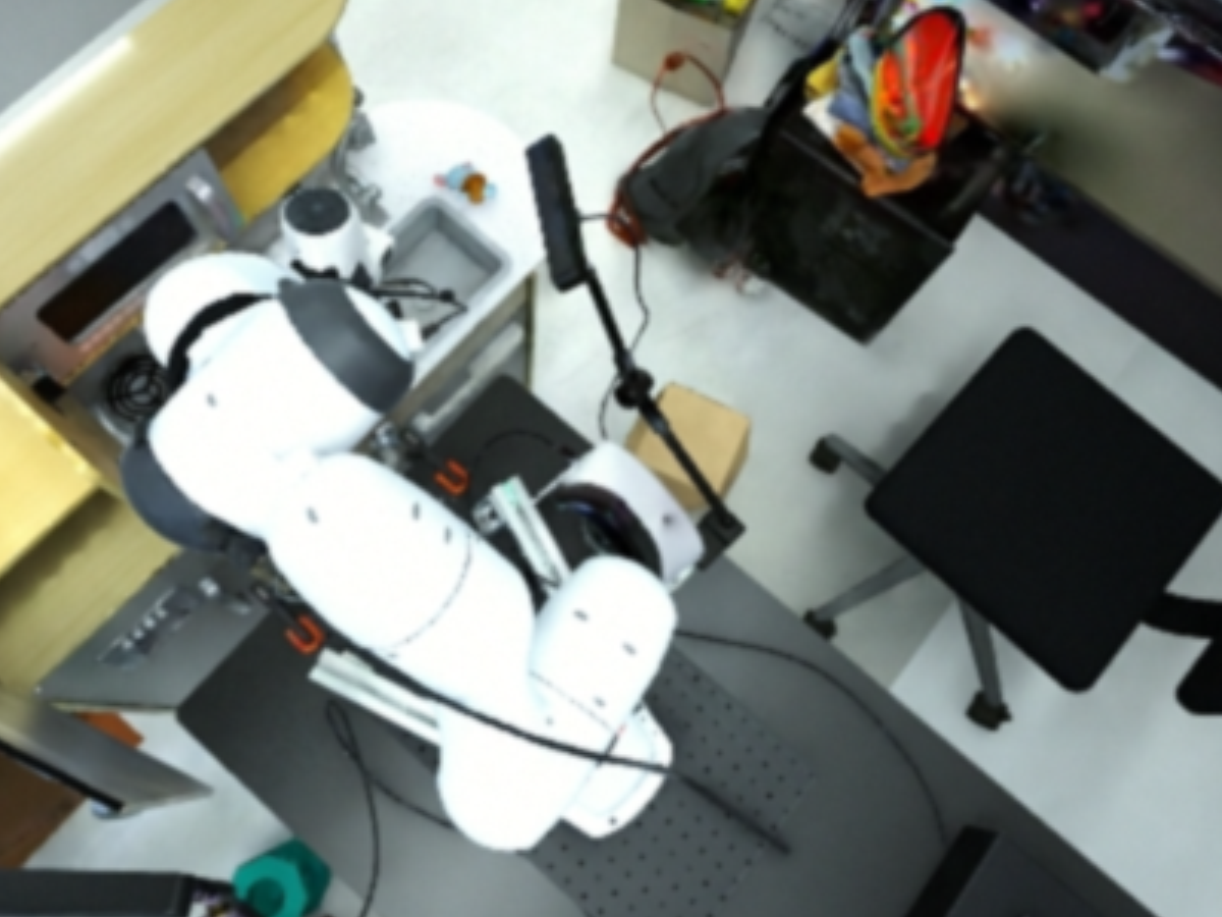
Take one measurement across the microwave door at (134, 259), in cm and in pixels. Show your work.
Physical size: about 31.4 cm
Edges: (9, 364), (225, 185)
Size in pixels = sqrt((225 - 9)^2 + (364 - 185)^2) = 281 px
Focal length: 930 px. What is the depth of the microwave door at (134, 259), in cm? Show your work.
Depth = focal length * physical size / size in pixels = 930 * 31.4 / 281 = 103.9 cm
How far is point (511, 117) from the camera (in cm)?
219.0
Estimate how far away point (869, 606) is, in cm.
191.0
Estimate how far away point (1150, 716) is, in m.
1.876
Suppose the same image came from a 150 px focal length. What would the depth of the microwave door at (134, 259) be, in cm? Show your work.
Depth = focal length * physical size / size in pixels = 150 * 31.4 / 281 = 16.8 cm
